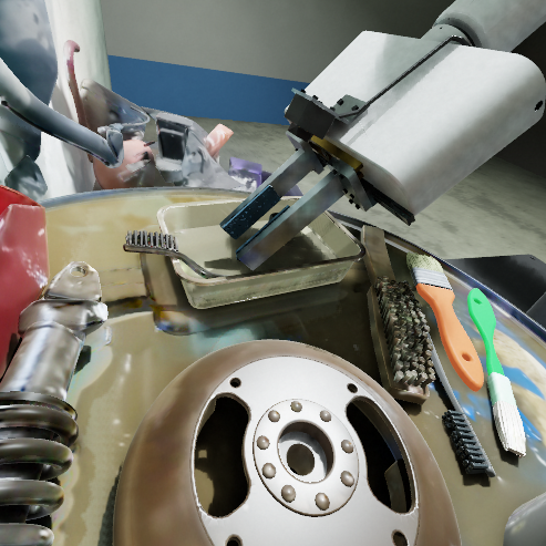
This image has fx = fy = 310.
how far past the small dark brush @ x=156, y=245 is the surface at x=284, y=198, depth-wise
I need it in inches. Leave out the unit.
4.8

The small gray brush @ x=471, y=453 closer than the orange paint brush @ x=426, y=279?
Yes.

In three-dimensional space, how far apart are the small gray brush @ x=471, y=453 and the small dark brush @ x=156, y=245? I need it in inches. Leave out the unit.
9.4

